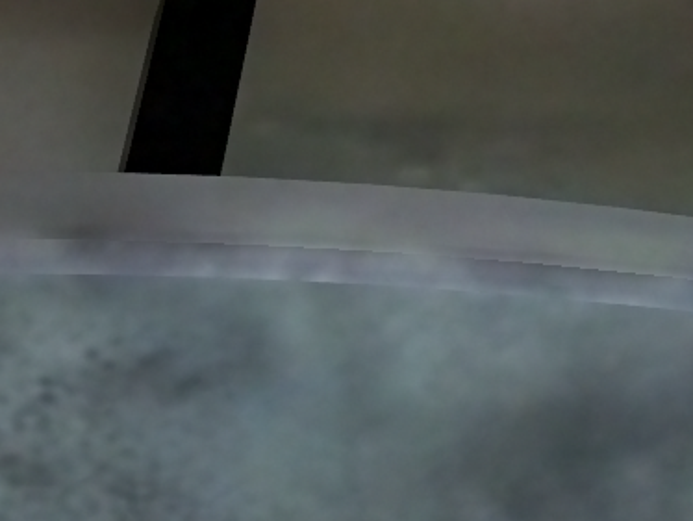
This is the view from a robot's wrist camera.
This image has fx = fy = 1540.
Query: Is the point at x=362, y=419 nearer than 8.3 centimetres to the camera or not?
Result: no
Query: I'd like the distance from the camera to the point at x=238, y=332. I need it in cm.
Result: 13.7 centimetres
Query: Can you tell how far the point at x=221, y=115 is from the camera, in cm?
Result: 83.2 centimetres
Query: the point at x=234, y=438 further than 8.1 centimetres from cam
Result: yes
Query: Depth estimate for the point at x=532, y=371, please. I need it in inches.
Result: 5.6 inches
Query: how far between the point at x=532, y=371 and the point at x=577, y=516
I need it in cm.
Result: 1.7 centimetres
